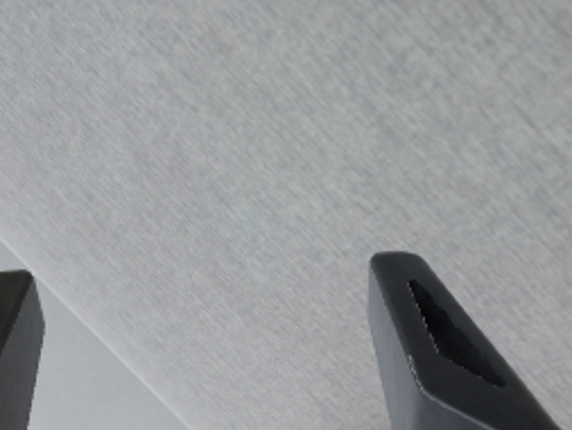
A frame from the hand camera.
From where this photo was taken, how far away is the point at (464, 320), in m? 0.083
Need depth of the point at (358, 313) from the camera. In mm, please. 246
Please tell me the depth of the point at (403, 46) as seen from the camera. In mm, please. 182
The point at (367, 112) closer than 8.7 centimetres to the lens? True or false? False.
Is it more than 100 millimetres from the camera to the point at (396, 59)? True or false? True.
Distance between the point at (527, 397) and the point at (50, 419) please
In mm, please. 593
